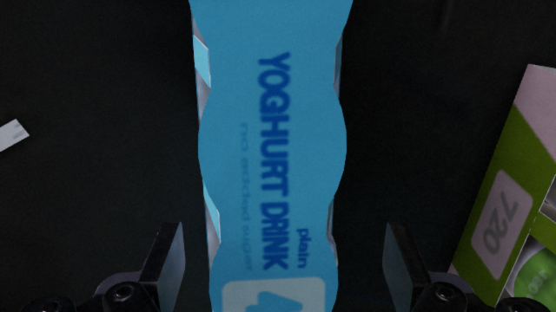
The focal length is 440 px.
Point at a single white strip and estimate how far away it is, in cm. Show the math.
Location: (18, 133)
Edge pixels: (4, 124), (15, 143)
Size in the image = √((15 - 4)² + (143 - 124)²) = 22 px
True size ≈ 1.3 cm
Distance from the camera = focal length × true size / size in the image = 440 × 1.3 / 22 = 26.0 cm
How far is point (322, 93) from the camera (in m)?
0.16
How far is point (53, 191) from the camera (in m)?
0.28
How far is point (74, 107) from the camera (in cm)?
26.2
